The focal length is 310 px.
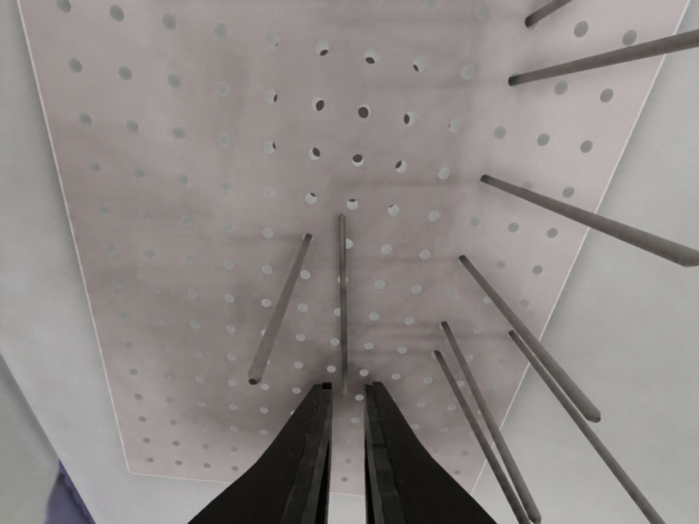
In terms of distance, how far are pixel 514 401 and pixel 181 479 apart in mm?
139

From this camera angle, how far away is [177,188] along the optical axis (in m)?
0.07

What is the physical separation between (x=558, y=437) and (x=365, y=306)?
101mm

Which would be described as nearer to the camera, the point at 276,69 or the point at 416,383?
the point at 276,69

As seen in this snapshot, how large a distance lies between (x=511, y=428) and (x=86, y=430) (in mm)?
164

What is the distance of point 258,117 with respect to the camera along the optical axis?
0.218ft

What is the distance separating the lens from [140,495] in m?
0.14

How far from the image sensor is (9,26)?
0.233 ft

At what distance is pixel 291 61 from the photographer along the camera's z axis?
0.06 metres

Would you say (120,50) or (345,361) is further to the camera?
(345,361)

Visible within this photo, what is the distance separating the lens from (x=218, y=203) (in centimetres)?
7.4

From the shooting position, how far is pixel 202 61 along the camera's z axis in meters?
0.06

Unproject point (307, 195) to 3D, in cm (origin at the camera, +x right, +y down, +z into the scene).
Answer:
(-1.0, -1.6, 7.7)

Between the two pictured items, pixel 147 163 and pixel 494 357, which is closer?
pixel 147 163

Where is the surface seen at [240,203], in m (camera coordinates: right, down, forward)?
(-0.026, -0.014, 0.074)

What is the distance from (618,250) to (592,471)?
0.326ft

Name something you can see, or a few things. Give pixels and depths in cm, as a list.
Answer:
- steel pin (342, 297): 8.1 cm

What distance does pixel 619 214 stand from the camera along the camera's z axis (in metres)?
0.09
